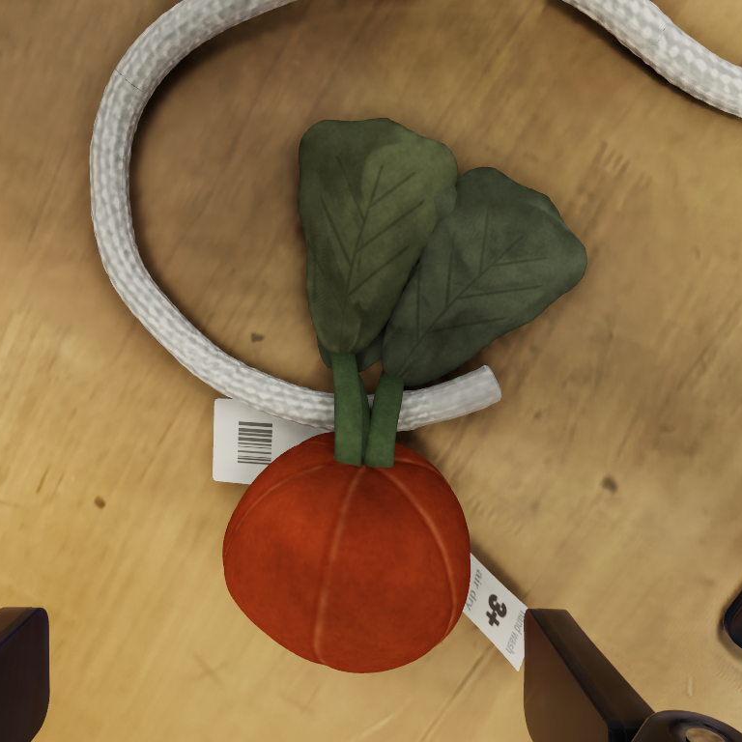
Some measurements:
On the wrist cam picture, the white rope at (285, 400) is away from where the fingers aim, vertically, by 35 mm up.
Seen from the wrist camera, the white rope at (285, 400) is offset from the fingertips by 11 mm left.
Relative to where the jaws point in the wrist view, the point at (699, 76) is 139 mm up.
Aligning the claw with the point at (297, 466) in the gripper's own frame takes 5 mm left and 17 mm up.
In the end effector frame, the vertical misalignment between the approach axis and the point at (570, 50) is 153 mm up.
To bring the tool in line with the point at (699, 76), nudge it right.
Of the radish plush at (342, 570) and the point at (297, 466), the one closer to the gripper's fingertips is the radish plush at (342, 570).
